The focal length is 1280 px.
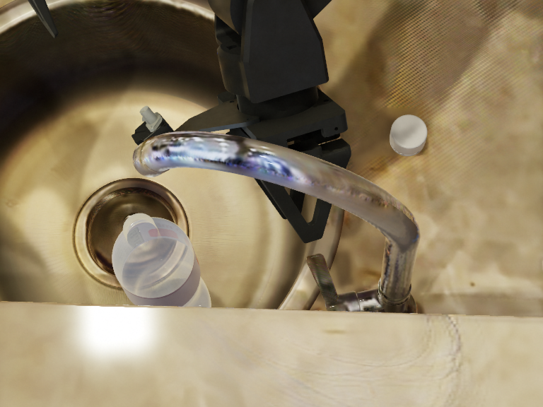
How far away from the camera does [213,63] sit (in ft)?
4.018

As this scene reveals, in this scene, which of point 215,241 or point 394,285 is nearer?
point 394,285

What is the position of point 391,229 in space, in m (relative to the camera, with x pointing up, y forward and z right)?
(-0.016, 0.781, 0.073)

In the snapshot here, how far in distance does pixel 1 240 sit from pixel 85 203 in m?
0.088

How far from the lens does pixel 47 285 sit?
4.018 ft

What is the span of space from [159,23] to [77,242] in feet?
0.745

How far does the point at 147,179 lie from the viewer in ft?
4.121

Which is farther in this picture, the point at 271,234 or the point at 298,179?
the point at 271,234

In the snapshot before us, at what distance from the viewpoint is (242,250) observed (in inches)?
48.41

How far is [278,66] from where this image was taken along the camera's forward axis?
85.5 centimetres

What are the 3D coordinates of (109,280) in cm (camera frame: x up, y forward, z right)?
(-7.4, 122.7, -15.6)

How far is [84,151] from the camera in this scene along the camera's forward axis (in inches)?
49.76

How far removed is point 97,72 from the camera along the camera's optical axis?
1.264m

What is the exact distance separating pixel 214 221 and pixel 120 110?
0.149 metres

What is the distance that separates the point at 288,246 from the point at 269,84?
1.242 ft

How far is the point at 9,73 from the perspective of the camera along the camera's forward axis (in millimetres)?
1200
